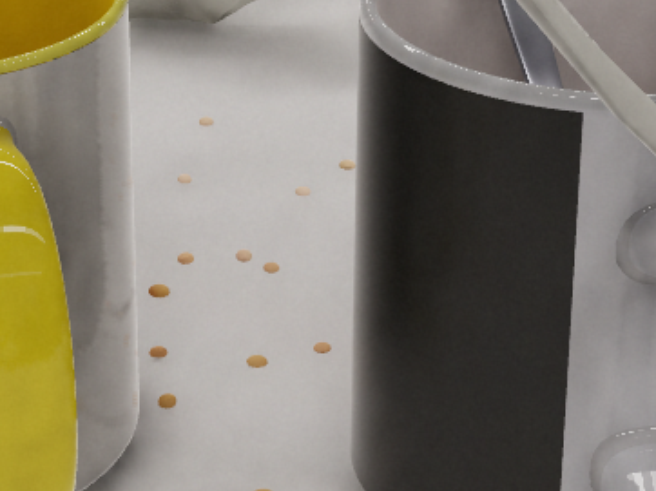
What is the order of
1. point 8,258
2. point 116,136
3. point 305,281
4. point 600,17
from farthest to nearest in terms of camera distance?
1. point 305,281
2. point 600,17
3. point 116,136
4. point 8,258

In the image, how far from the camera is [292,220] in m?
0.51

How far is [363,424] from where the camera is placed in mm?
388

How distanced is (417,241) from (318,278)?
0.13 m

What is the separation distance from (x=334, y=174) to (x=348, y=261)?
0.05m

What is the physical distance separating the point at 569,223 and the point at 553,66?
6.1cm

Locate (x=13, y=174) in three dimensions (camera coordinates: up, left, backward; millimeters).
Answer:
(12, 52, -330)

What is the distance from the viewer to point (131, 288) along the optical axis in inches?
15.65

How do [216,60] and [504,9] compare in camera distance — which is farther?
[216,60]

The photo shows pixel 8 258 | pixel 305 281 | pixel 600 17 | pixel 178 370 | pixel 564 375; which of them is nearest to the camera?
pixel 8 258

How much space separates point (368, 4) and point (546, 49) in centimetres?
4.6

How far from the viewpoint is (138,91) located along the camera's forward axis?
578 millimetres

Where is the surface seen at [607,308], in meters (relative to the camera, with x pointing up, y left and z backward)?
(-0.011, -0.047, -0.341)

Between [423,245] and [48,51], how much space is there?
0.243ft

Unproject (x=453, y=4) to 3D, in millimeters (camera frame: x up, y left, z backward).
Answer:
(48, -25, -397)

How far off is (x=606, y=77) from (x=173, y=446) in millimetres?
255

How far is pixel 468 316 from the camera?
35.1cm

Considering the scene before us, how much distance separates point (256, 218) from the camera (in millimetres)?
508

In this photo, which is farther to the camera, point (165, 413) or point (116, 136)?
point (165, 413)

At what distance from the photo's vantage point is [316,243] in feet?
1.63

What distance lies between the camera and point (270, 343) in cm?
45.3

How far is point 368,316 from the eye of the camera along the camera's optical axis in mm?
375

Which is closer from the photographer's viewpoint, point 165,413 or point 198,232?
point 165,413
